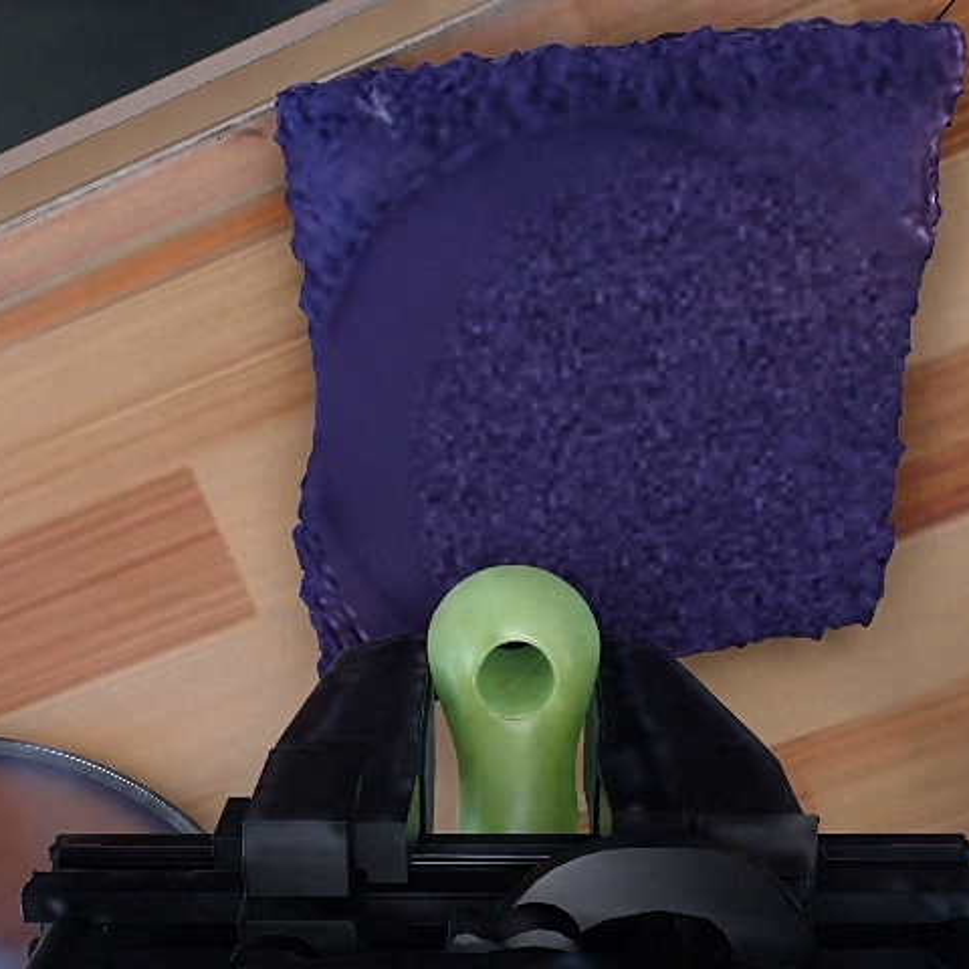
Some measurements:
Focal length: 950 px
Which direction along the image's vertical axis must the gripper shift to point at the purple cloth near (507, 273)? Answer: up
